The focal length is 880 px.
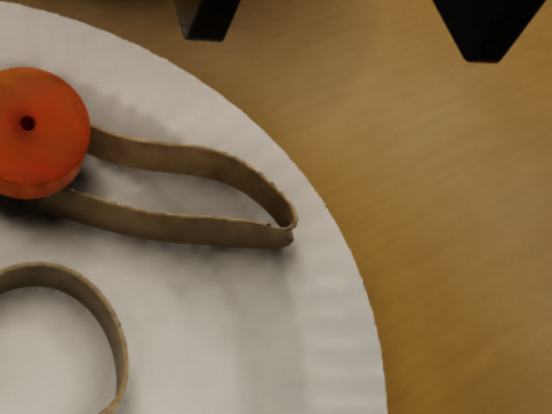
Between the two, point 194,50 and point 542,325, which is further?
point 194,50

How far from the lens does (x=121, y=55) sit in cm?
27.8

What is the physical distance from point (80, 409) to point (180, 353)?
0.104 feet

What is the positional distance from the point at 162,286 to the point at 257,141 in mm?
56

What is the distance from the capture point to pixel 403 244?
0.29 meters

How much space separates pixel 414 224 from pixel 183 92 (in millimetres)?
89

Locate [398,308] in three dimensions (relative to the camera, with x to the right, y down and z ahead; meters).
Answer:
(0.038, 0.032, 0.274)

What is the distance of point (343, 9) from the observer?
357 mm

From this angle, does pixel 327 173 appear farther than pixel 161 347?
Yes

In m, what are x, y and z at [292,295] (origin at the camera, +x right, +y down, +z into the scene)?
(0.005, 0.025, 0.249)

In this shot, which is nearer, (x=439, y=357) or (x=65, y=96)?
(x=65, y=96)

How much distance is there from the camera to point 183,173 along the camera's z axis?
0.27 meters

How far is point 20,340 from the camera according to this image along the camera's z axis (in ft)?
0.74

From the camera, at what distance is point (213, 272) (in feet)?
0.84

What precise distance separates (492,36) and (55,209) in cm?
13.6

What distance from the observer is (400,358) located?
10.37 inches

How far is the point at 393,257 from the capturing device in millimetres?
286
